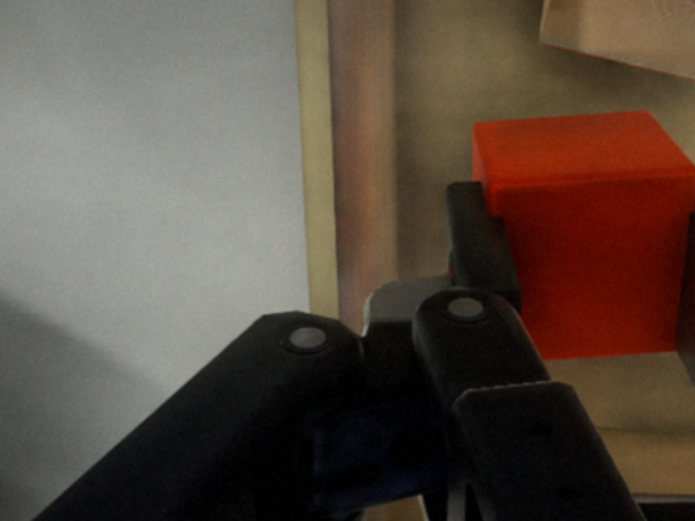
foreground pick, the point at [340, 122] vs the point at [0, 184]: The point at [340, 122]
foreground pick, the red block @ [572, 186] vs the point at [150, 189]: The red block @ [572, 186]
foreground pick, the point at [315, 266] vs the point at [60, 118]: The point at [315, 266]
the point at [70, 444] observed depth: 270 mm
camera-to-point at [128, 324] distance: 250 mm
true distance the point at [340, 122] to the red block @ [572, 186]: 34 mm
